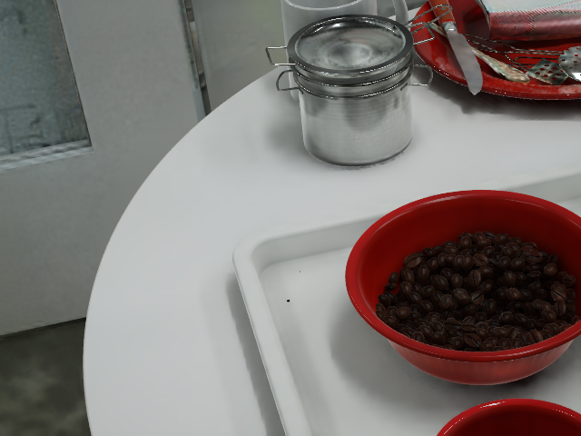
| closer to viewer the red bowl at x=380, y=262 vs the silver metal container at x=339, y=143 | The red bowl |
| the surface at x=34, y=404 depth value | 70.9 inches |
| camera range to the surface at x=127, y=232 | 34.5 inches |
